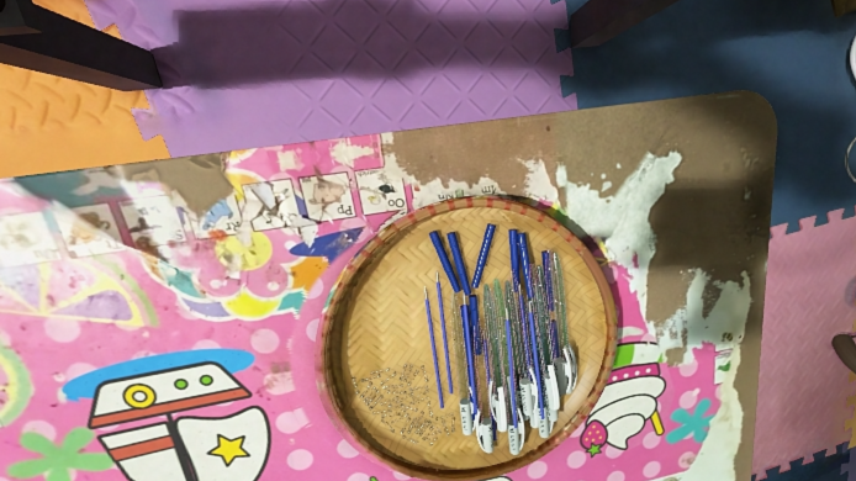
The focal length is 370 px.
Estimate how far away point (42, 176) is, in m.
0.254
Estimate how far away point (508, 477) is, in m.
0.384
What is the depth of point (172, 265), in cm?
28.1
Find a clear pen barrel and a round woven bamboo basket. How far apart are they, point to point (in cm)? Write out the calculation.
Clear pen barrel: pixel (498, 384), depth ≈ 33.2 cm
Round woven bamboo basket: pixel (394, 333), depth ≈ 32.2 cm
Difference in the image plane ≈ 10.4 cm
Depth difference = 33.2 − 32.2 = 1.0 cm
Distance = √(difference in the image plane² + depth difference²) = √(10.4² + 1.0²) = 10.4 cm
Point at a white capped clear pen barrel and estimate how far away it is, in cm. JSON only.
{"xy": [544, 354], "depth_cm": 32.4}
